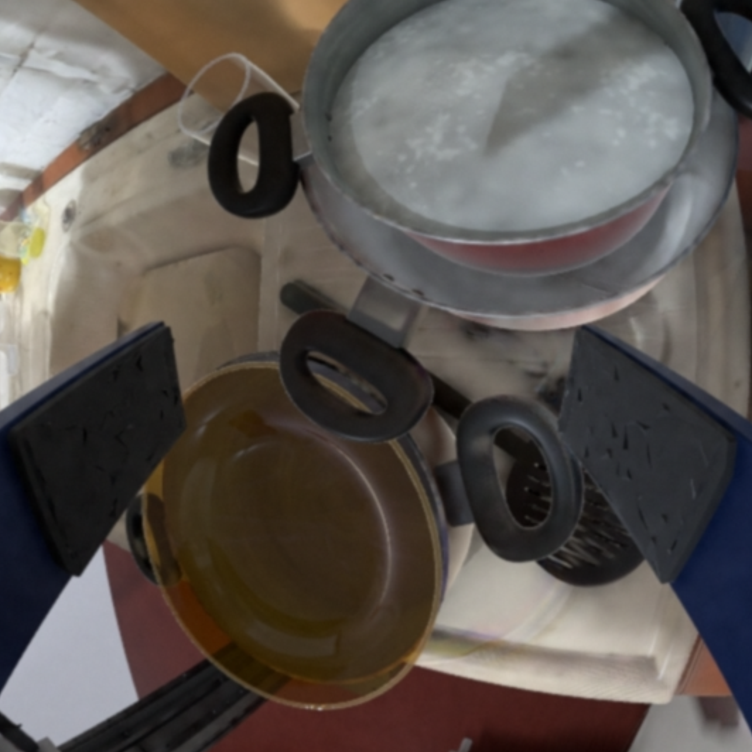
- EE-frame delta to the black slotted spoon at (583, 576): Right 5 in, down 6 in and forward 3 in.
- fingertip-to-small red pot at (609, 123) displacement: Right 4 in, up 3 in and forward 3 in.
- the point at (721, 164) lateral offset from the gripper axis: Right 6 in.
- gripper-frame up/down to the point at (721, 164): Up 3 in.
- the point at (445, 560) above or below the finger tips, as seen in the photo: Below.
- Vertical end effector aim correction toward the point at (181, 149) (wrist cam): Up.
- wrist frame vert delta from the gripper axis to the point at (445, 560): Down 5 in.
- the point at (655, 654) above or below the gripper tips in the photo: Below.
